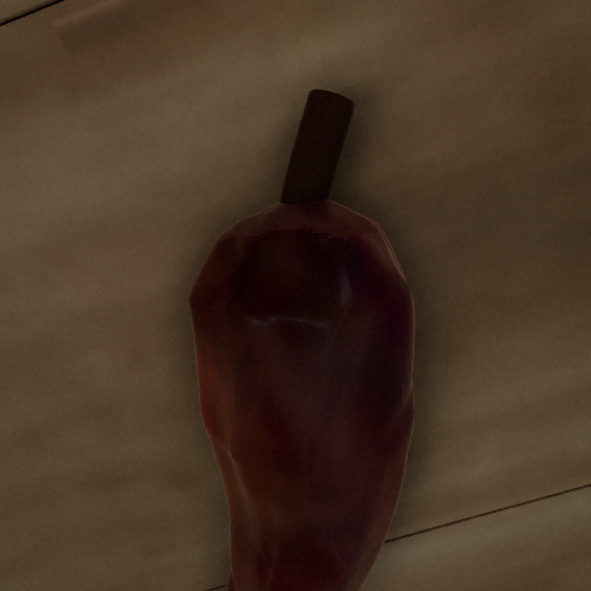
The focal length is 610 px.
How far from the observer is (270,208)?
0.123 m

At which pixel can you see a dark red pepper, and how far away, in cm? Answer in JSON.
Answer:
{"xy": [279, 300], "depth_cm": 11.4}

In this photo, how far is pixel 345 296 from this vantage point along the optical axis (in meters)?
0.111

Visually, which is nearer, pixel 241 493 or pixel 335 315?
pixel 335 315

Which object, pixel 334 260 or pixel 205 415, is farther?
pixel 205 415

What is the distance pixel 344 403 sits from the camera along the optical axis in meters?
0.116

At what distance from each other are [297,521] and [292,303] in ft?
0.169

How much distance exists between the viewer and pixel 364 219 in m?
0.120

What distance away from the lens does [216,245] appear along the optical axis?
4.92 inches

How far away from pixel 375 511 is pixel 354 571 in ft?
0.063

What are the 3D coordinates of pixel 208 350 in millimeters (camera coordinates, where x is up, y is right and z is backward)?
(-11, -18, -127)

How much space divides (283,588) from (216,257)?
81 mm

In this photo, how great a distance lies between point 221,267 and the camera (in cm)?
12.2

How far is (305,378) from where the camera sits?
115 millimetres

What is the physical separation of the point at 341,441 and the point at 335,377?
0.014 m

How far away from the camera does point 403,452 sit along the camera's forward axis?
13.0cm

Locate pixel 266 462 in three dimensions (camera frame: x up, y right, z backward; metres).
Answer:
(-0.035, -0.006, -0.125)
